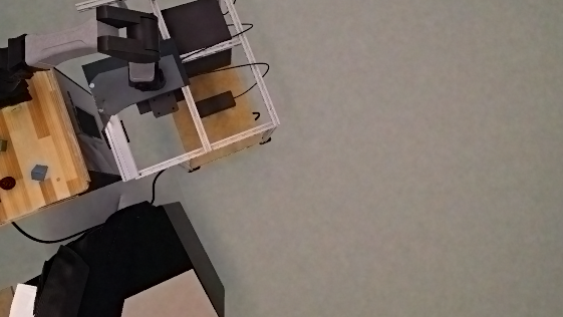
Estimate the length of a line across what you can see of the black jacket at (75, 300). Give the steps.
Real size ≈ 22.1 cm
Endpoints: (36, 289), (121, 314)
Size in pixels = √((121 − 36)² + (314 − 289)²) = 89 px
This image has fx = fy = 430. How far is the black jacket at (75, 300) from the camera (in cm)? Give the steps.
Depth = focal length × real size ÷ size in pixels = 430 × 22.1 ÷ 89 = 106.8 cm
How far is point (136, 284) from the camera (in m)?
1.167
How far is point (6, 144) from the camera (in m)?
1.121
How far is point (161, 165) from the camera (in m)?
1.204
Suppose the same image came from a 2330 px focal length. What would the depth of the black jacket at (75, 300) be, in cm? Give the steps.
Depth = focal length × real size ÷ size in pixels = 2330 × 22.1 ÷ 89 = 578.6 cm
